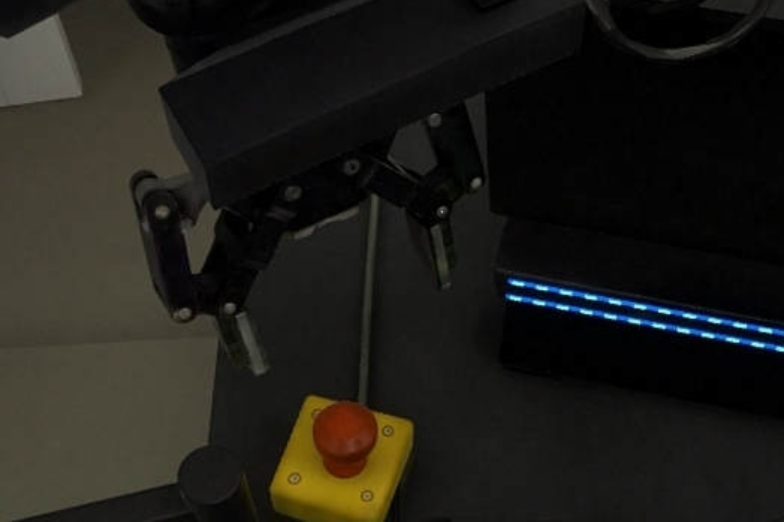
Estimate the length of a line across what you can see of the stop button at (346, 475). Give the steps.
Real size ≈ 7.3 cm
Opposite edges: (284, 454), (394, 492)
Size in pixels = sqrt((394 - 284)^2 + (492 - 454)^2) = 116 px
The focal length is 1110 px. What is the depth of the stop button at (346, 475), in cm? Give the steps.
Distance from the camera = focal length * real size / size in pixels = 1110 * 7.3 / 116 = 69.9 cm
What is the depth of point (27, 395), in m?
1.695
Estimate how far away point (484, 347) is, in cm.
78.5
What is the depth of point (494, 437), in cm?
75.0
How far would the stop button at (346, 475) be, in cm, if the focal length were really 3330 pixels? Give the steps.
Distance from the camera = focal length * real size / size in pixels = 3330 * 7.3 / 116 = 209.6 cm
